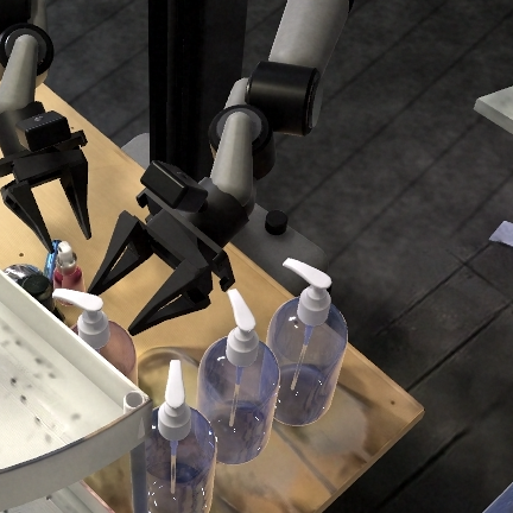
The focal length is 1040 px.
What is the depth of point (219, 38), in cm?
147.1
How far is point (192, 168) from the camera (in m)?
1.667
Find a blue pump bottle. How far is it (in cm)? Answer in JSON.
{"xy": [240, 386], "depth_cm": 88.5}
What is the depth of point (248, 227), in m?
1.881
